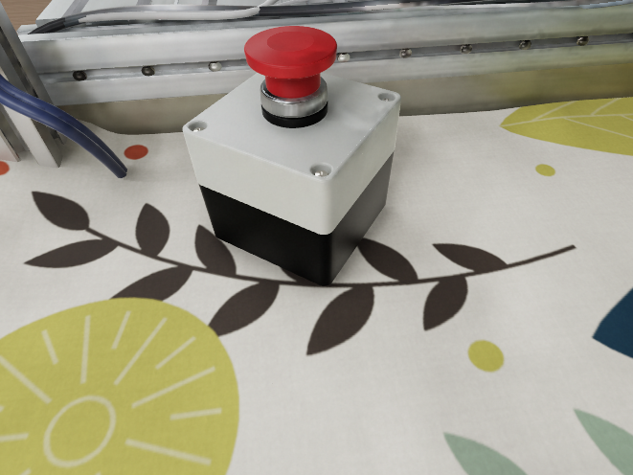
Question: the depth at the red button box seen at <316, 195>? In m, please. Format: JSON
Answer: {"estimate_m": 0.165}

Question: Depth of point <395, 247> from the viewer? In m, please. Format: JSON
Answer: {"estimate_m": 0.225}

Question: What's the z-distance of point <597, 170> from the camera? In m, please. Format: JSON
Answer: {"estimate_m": 0.263}

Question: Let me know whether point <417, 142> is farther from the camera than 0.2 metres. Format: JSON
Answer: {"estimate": true}

